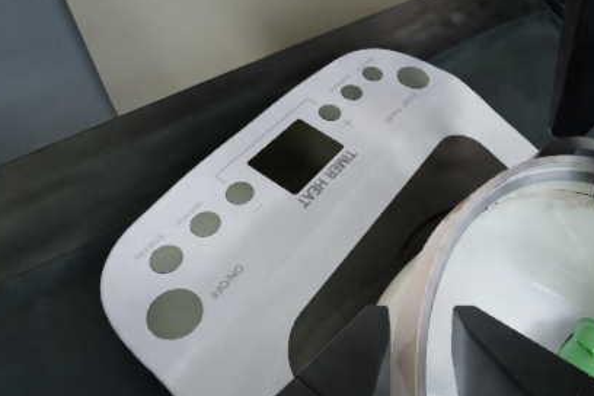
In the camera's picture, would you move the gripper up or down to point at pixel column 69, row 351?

Down.

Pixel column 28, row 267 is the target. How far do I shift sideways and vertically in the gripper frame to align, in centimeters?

11.0 centimetres left and 1.0 centimetres down.

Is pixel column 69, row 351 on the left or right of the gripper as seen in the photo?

Left.

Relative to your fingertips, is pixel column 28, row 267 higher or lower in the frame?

Higher.

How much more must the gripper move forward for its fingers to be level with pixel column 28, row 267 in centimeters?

Approximately 5.7 centimetres.

